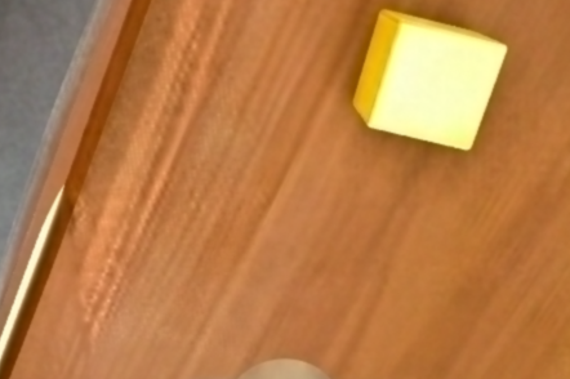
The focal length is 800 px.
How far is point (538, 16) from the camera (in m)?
0.235
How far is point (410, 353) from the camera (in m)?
0.278
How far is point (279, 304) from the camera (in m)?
0.272
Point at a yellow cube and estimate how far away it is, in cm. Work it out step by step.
Pixel: (415, 84)
Edge pixels: (411, 136), (445, 24)
Span in pixels = √((445 − 411)² + (136 − 24)²) = 117 px
Physical span ≈ 3.1 cm
Distance = focal length × physical span / span in pixels = 800 × 3.1 / 117 = 21.2 cm
